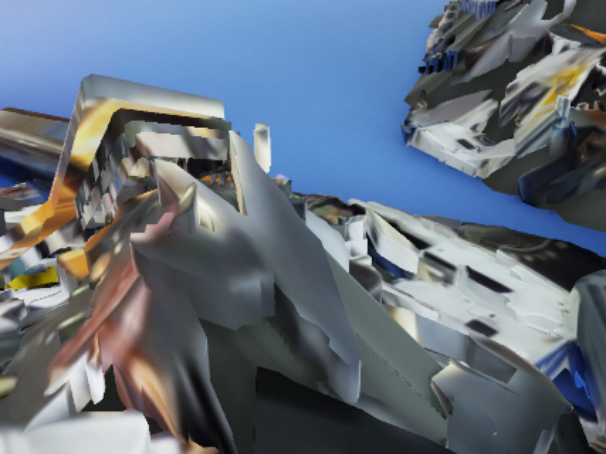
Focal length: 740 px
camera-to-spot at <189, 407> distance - 8.5 cm
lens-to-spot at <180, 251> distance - 8.5 cm
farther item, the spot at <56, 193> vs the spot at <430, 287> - the spot at <430, 287>
